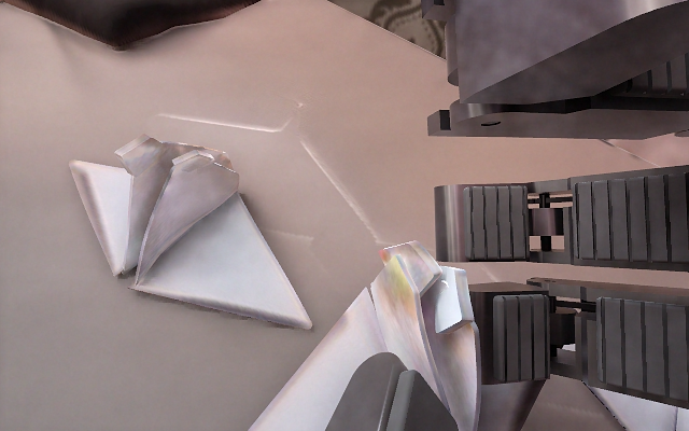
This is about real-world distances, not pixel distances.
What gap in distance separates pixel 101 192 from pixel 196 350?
0.091m

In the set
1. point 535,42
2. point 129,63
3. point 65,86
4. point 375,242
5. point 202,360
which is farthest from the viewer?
point 129,63

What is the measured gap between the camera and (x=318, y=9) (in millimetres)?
338

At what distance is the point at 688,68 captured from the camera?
0.055m

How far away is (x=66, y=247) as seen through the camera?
0.160 metres

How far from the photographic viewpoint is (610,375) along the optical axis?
8.9 cm

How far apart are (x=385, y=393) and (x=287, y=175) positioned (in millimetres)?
153

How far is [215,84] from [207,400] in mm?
191

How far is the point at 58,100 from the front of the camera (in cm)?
21.0

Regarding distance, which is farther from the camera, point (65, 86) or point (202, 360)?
point (65, 86)

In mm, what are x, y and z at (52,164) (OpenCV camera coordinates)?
(-144, -25, 184)

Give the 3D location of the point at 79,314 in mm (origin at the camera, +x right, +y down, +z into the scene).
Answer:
(-103, 38, 145)

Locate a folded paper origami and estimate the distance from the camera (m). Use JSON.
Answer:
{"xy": [132, 218], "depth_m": 0.144}

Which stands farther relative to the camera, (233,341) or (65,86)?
(65,86)

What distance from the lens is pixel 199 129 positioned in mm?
217

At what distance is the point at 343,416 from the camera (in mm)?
75

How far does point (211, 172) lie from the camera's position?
0.162 m

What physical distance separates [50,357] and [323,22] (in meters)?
0.304
